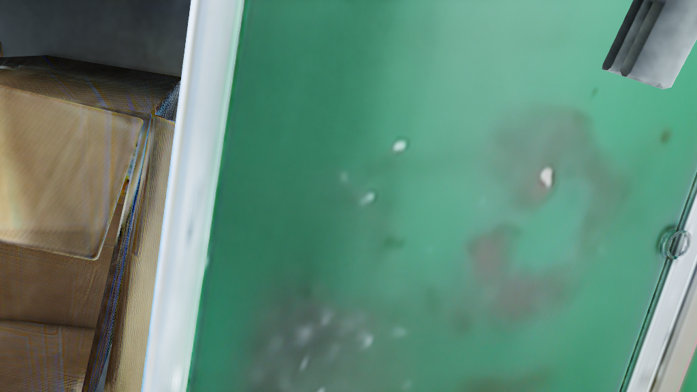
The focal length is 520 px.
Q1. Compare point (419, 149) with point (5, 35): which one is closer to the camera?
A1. point (419, 149)

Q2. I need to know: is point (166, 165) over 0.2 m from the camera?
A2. Yes.

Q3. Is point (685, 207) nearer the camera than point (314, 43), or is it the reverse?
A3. point (314, 43)

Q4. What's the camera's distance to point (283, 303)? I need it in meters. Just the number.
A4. 0.235

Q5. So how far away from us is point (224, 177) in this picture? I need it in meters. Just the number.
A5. 0.214

